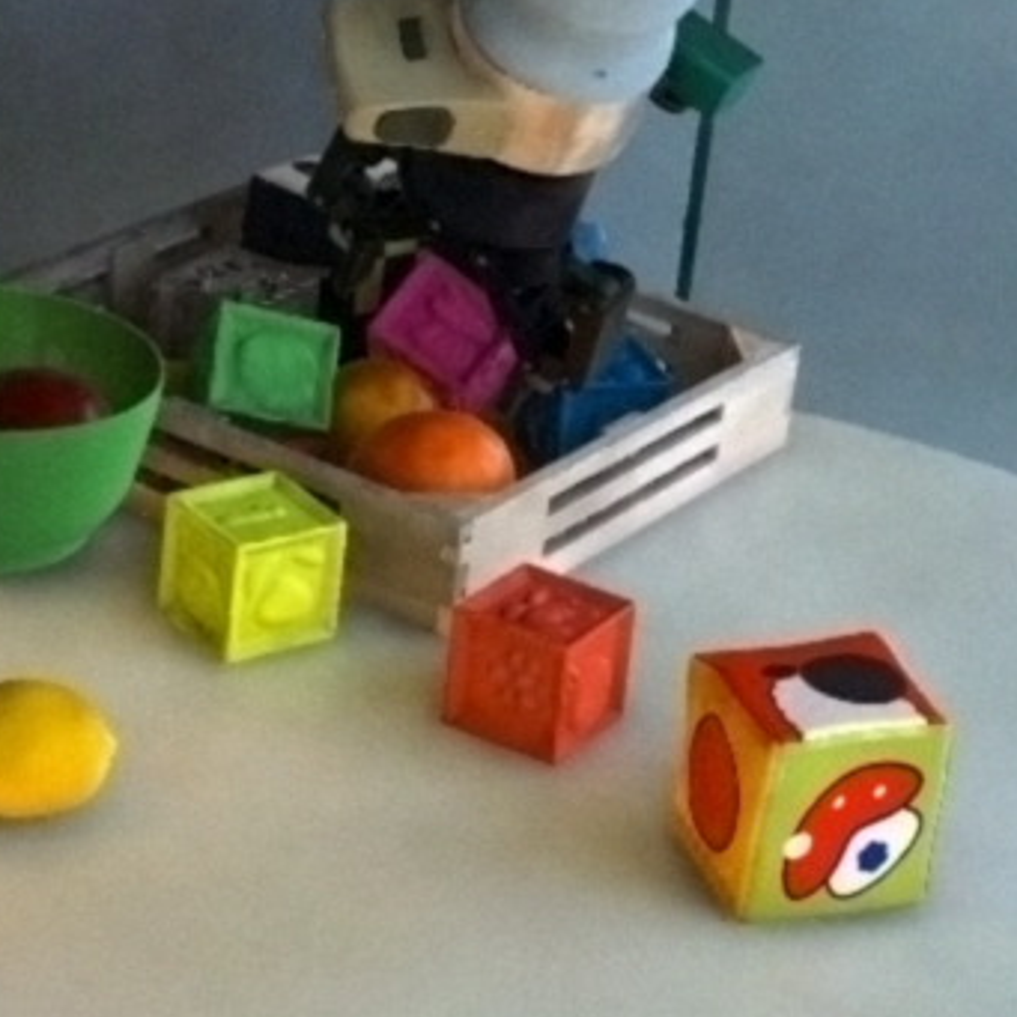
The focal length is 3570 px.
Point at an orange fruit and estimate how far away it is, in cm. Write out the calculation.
Position in the image: (436, 439)
Edge pixels: (352, 453), (506, 449)
Apparent size = √((506 - 352)² + (453 - 449)²) = 154 px
Actual size ≈ 6.5 cm
Depth = focal length × actual size / apparent size = 3570 × 6.5 / 154 = 150.7 cm
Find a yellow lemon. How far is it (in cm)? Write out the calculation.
Position in the image: (13, 764)
Edge pixels: (26, 680), (26, 817)
Apparent size = 817 - 680 = 137 px
Actual size ≈ 5.0 cm
Depth = focal length × actual size / apparent size = 3570 × 5.0 / 137 = 130.3 cm
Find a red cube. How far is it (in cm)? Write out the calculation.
Position in the image: (550, 663)
Edge pixels: (526, 757), (549, 570)
Apparent size = √((549 - 526)² + (757 - 570)²) = 188 px
Actual size ≈ 8.0 cm
Depth = focal length × actual size / apparent size = 3570 × 8.0 / 188 = 151.9 cm
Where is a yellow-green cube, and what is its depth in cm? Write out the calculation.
Position in the image: (231, 594)
Edge pixels: (161, 559), (339, 576)
Apparent size = √((339 - 161)² + (576 - 559)²) = 179 px
Actual size ≈ 7.4 cm
Depth = focal length × actual size / apparent size = 3570 × 7.4 / 179 = 147.6 cm
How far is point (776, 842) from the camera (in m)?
1.31
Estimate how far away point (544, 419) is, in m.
1.63
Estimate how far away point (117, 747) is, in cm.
137.9
